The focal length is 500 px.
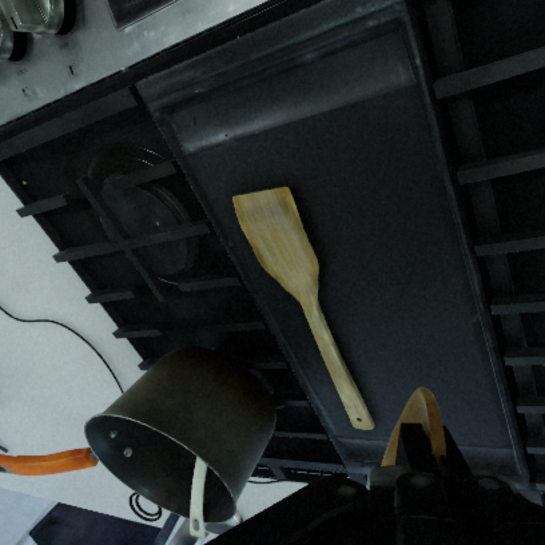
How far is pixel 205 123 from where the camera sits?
44.3cm

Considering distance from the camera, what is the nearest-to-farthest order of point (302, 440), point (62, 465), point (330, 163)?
point (330, 163), point (62, 465), point (302, 440)

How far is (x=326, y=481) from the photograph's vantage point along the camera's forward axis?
0.367 ft

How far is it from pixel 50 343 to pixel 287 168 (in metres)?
0.602

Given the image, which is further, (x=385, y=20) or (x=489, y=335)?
(x=489, y=335)

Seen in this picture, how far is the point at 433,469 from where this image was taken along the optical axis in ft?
0.399

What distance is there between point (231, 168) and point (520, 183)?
23.8cm

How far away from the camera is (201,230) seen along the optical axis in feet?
1.648

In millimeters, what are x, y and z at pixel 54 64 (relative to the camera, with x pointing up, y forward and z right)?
(179, 510, -186)

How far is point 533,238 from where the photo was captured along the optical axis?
34.1 cm

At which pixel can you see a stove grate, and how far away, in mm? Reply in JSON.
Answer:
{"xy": [48, 131], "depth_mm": 523}

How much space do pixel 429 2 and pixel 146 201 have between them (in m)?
0.343

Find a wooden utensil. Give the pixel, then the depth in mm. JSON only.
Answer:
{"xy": [265, 234], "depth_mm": 459}

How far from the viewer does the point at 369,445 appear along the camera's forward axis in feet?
1.924

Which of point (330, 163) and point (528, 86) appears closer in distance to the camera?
point (528, 86)

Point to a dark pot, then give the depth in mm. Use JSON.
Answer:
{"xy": [201, 389], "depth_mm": 550}

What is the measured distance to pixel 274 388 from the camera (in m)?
0.665

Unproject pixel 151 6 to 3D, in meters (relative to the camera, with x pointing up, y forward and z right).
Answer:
(0.198, 0.429, -0.086)

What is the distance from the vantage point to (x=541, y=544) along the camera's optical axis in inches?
3.15

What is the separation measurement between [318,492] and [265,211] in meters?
0.353
